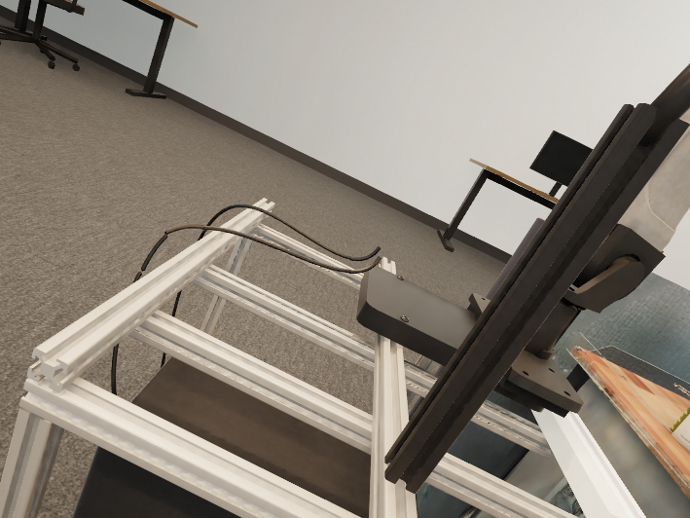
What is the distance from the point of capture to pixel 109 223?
5.095ft

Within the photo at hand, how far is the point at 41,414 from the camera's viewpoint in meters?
0.23

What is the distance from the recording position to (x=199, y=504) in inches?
11.88

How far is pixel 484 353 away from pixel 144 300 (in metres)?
0.22

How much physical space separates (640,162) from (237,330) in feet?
4.04

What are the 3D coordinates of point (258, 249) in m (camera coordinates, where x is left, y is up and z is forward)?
(0.382, 0.039, 1.991)

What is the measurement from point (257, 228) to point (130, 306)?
1.131 feet

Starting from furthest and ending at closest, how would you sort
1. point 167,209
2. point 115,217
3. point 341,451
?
point 167,209 → point 115,217 → point 341,451

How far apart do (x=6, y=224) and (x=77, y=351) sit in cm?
132.2

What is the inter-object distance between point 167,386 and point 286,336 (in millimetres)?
1083

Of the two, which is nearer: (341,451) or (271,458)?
(271,458)

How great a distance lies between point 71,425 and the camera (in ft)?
0.76

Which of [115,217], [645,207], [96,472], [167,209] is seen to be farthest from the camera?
[167,209]

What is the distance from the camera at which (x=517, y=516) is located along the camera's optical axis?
0.35m

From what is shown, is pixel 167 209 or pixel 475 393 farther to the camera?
pixel 167 209

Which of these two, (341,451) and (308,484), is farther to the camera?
(341,451)

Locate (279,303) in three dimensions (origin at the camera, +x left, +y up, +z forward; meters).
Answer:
(0.066, -0.044, 0.454)

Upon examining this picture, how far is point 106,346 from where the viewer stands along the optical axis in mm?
263

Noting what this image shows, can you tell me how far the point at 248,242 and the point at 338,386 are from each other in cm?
80.2

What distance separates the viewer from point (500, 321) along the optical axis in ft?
0.75

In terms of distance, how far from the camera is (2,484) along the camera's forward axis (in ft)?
0.81

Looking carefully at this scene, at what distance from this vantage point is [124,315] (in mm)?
276

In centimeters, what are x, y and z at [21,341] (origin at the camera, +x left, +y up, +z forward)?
(67.4, -17.1, 89.6)
